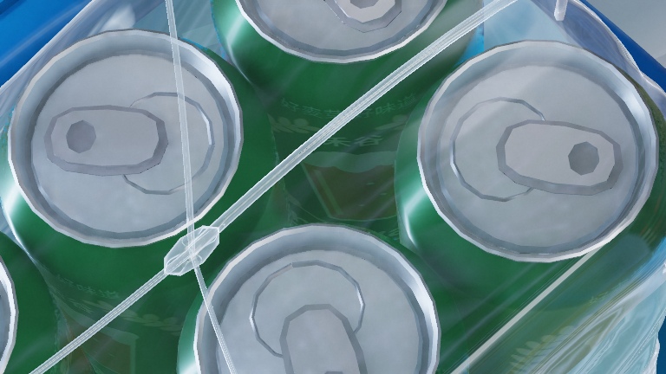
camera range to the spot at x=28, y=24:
66.4cm
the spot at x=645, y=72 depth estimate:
64.7cm
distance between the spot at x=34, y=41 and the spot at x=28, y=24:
0.5cm
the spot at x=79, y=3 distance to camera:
66.7cm
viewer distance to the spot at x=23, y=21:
66.4cm
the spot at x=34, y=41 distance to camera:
66.4cm
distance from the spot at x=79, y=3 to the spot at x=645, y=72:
16.5cm
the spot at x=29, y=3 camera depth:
66.7cm
